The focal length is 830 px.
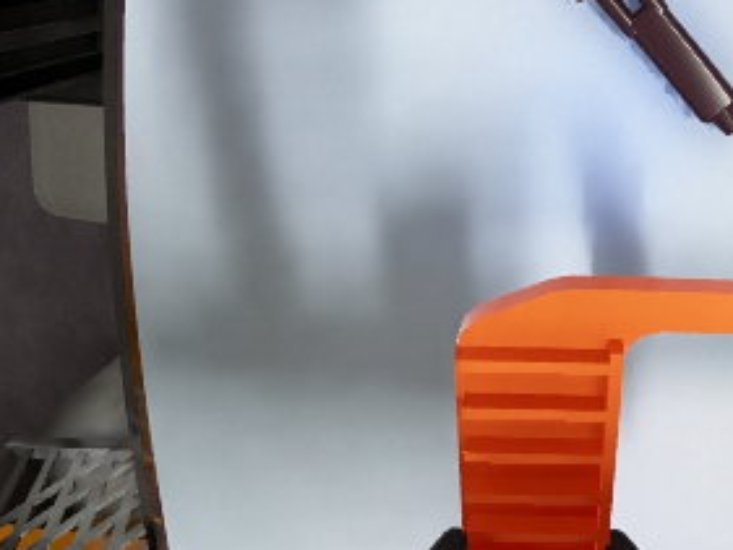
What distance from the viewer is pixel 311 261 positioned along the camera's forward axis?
19.2 centimetres

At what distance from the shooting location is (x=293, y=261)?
0.193m

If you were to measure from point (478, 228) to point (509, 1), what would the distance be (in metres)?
0.048

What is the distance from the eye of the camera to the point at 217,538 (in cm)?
23.5

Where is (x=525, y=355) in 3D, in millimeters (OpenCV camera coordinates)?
(18, 9, 90)

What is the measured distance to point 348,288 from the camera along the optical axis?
191 millimetres

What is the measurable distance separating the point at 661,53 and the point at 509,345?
81 millimetres

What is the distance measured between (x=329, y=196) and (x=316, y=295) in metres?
0.025

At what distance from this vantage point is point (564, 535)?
9.7cm

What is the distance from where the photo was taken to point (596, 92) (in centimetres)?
15.7

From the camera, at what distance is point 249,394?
0.694 ft

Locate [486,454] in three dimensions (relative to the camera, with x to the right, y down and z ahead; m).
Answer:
(0.014, 0.021, 0.094)

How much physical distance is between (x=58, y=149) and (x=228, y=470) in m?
0.736

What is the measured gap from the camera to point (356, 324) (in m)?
0.194

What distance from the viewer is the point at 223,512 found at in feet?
0.756

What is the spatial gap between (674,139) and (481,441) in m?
0.089

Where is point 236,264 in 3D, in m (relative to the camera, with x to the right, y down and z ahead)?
(-0.031, -0.003, 0.198)
